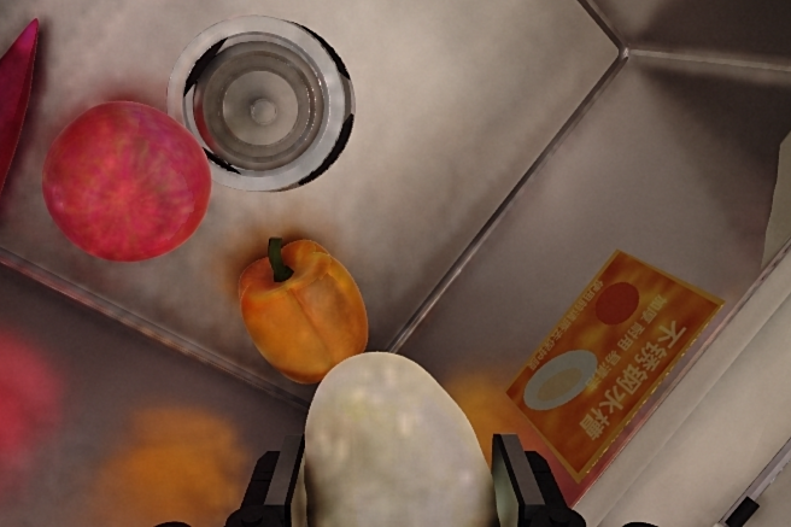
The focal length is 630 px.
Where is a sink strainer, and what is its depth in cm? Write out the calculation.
Location: (261, 110)
Opposite edges: (212, 151), (303, 59)
Size in pixels = sqrt((303 - 212)^2 + (151 - 59)^2) = 129 px
True size ≈ 8.2 cm
Distance = focal length * true size / size in pixels = 630 * 8.2 / 129 = 40.0 cm
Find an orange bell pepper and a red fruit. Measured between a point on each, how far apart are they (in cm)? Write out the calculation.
Orange bell pepper: pixel (326, 309), depth ≈ 38.0 cm
Red fruit: pixel (151, 168), depth ≈ 31.8 cm
Offset in the image plane ≈ 11.3 cm
Depth offset = 38.0 - 31.8 = 6.2 cm
Distance = sqrt(offset in the image plane^2 + depth offset^2) = sqrt(11.3^2 + 6.2^2) = 12.9 cm
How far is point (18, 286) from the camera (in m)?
0.365
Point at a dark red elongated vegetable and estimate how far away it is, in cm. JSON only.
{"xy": [5, 97], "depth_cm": 32.7}
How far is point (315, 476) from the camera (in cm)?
16.6
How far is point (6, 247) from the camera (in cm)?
37.4
